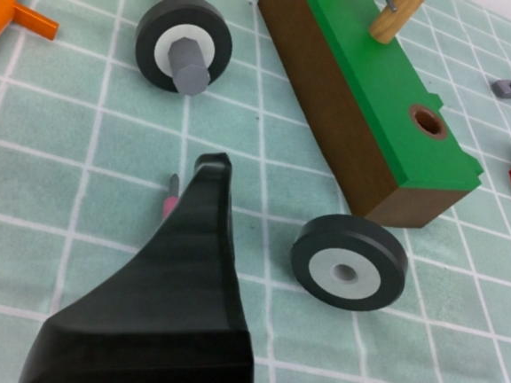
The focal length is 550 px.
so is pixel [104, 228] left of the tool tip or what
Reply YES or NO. YES
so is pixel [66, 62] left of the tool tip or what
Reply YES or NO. YES
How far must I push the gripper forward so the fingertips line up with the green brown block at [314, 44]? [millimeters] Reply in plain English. Counting only the direction the gripper points, the green brown block at [314, 44] is ahead of the jaw tips by 231 millimeters.
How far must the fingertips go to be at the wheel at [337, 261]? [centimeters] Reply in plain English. Right now, the wheel at [337, 261] is 12.7 centimeters from the gripper tips.
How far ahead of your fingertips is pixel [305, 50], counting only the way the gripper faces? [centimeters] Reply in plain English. Along where the gripper points, the separation between its tips and pixel [305, 50] is 23.7 centimeters.
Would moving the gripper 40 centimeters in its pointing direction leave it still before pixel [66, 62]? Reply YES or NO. NO
